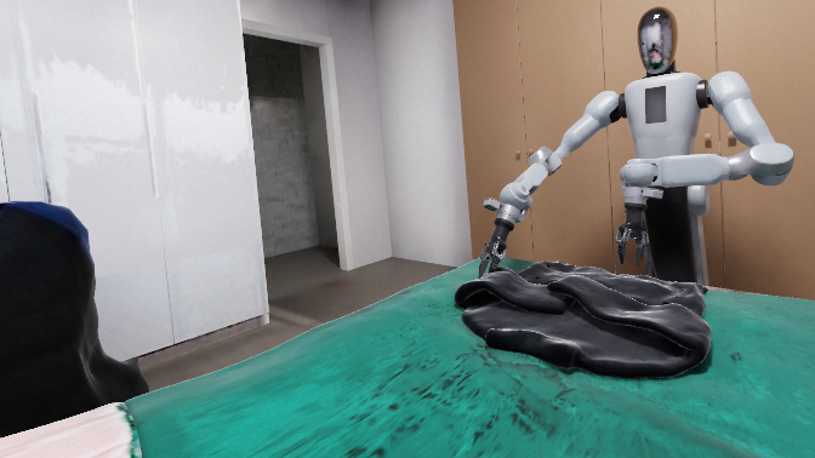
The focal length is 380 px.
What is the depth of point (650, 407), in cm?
62.7
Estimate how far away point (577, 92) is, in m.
2.125
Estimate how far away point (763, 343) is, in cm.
80.5
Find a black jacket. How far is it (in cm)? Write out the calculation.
Pixel: (582, 309)
Endpoints: (453, 298), (710, 339)
Span in the image = √((710 - 453)² + (339 - 298)²) = 260 px
Real span ≈ 61.5 cm
Distance = focal length · real span / span in the image = 380 · 61.5 / 260 = 89.9 cm
